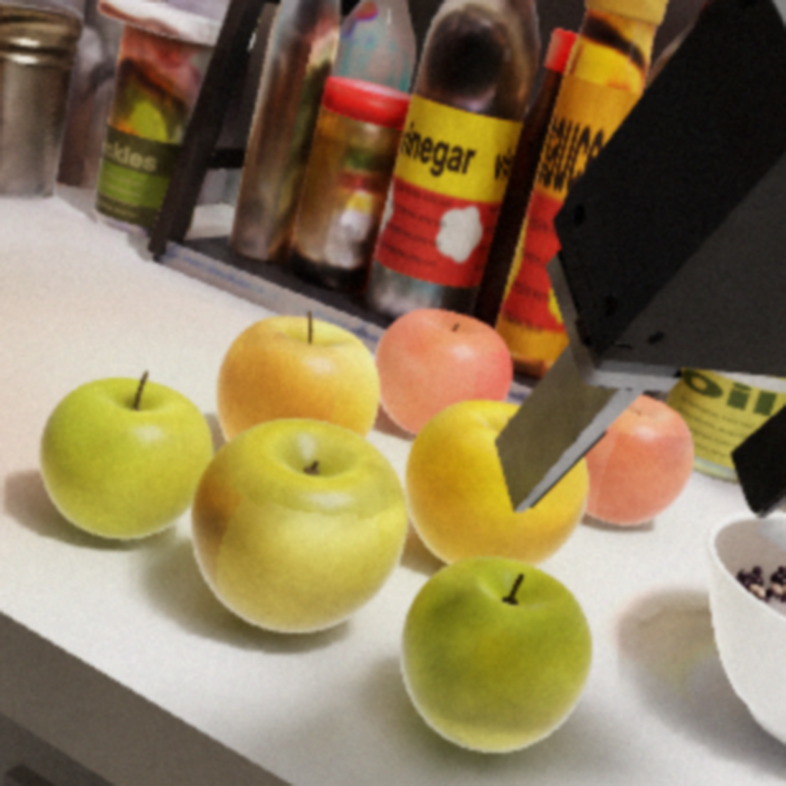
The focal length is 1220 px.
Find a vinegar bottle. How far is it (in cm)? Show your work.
Pixel: (478, 131)
Endpoints: (410, 103), (520, 130)
Apparent size = √((520 − 410)² + (130 − 103)²) = 113 px
True size ≈ 7.2 cm
Depth = focal length × true size ÷ apparent size = 1220 × 7.2 ÷ 113 = 77.7 cm
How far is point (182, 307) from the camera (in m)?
0.778
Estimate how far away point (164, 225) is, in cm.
84.4
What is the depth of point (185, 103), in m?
0.885
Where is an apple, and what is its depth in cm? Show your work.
Pixel: (312, 514)
Endpoints: (191, 525), (408, 525)
Apparent size = 408 − 191 = 217 px
True size ≈ 7.7 cm
Depth = focal length × true size ÷ apparent size = 1220 × 7.7 ÷ 217 = 43.3 cm
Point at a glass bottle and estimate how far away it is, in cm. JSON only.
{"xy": [274, 121], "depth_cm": 83.6}
